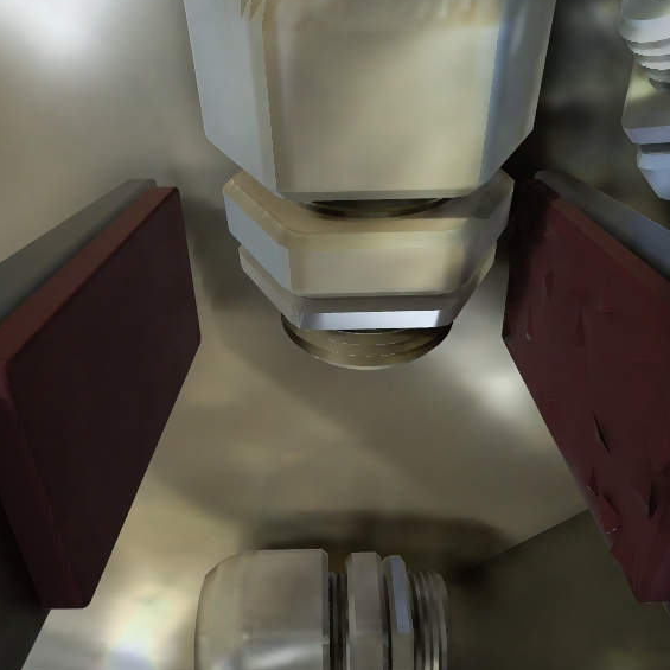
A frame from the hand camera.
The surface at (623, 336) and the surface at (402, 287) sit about 19 millimetres from each other.
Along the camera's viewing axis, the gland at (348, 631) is 105 millimetres out.
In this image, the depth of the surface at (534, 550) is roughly 123 millimetres.
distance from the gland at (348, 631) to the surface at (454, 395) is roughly 46 millimetres
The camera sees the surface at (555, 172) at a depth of 69 millimetres.
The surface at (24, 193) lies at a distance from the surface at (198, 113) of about 26 millimetres.
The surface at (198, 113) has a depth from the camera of 73 millimetres.
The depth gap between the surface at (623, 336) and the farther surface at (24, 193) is 34 millimetres.
